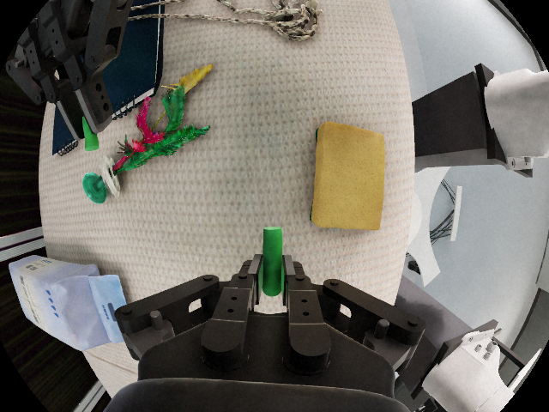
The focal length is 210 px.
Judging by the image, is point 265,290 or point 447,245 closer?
point 265,290

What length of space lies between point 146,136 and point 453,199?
145.4 centimetres

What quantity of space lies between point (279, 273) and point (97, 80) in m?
0.187

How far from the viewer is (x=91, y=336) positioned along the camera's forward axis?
0.167 meters

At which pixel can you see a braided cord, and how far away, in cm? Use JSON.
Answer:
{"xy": [280, 21], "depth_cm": 17.4}

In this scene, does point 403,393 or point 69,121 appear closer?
point 69,121

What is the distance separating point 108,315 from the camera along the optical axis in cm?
18.8

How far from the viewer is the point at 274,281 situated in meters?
0.143

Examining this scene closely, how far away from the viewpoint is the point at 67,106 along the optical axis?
8.4 centimetres

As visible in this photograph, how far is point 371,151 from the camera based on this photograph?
6.74 inches

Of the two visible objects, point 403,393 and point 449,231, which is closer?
point 403,393

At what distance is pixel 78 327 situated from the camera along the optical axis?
156 mm

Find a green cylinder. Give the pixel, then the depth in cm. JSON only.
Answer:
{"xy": [270, 271], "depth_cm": 14.3}

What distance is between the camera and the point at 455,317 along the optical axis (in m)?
0.321

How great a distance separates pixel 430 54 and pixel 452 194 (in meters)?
0.939

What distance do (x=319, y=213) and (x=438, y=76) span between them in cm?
149.7

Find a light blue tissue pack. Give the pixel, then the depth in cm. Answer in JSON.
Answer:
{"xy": [57, 284], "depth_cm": 14.1}

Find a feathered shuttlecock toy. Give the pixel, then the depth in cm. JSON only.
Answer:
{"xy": [99, 196], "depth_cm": 18.3}

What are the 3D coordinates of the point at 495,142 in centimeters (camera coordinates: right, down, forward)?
(34.0, -9.8, 18.4)

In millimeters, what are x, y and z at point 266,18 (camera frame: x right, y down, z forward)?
(-9, -218, 176)

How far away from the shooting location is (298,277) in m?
0.108
